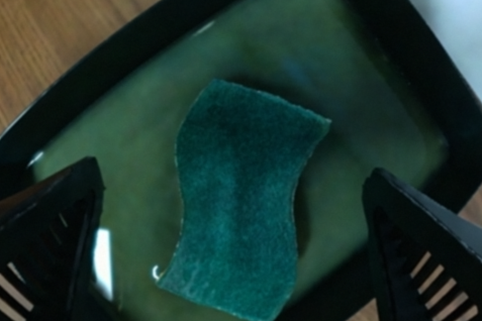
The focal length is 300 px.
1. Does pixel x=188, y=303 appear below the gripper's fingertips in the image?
Yes
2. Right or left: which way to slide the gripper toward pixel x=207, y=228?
Left
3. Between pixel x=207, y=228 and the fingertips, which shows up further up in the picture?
The fingertips
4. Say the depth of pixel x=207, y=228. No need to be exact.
14 cm
